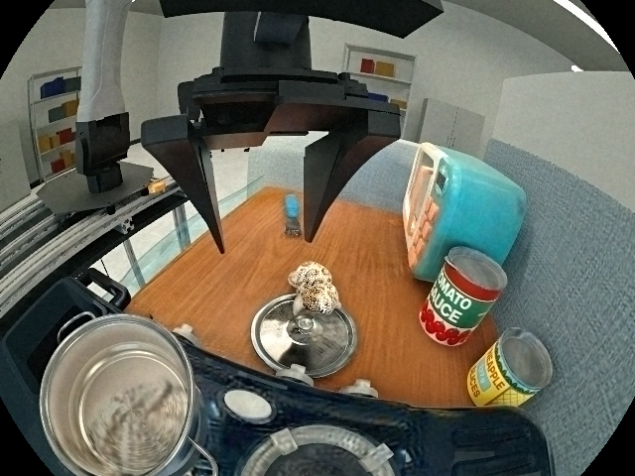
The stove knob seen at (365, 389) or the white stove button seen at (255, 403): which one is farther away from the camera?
stove knob
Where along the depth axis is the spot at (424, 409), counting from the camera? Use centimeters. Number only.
12
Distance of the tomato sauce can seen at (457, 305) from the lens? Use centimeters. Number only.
19
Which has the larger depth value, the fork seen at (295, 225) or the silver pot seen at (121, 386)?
fork
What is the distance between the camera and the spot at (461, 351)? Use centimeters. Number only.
20
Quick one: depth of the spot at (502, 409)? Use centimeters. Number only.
11
